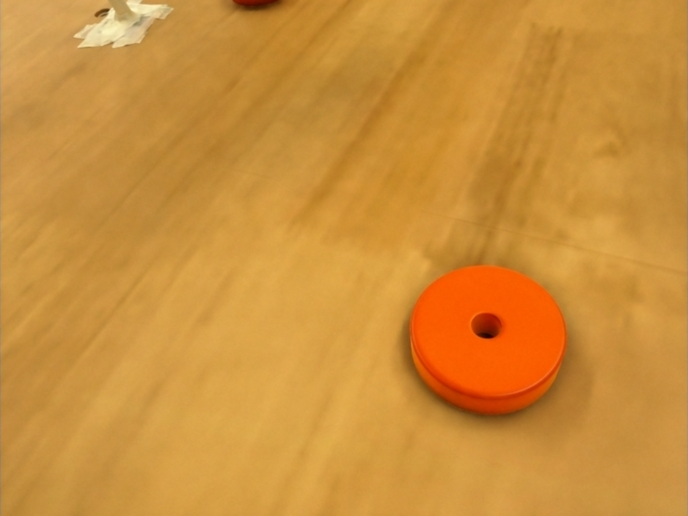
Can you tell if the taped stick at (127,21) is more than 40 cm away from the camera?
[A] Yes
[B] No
B
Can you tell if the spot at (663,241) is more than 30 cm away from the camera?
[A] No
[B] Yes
A
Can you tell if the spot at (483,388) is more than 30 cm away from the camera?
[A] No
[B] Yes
A
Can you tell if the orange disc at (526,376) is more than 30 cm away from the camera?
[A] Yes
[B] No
B
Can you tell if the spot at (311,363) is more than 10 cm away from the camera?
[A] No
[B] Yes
B
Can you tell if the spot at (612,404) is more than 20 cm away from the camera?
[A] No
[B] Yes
A
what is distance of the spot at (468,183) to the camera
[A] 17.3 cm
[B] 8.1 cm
A
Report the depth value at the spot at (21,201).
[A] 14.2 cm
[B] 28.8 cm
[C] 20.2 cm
C
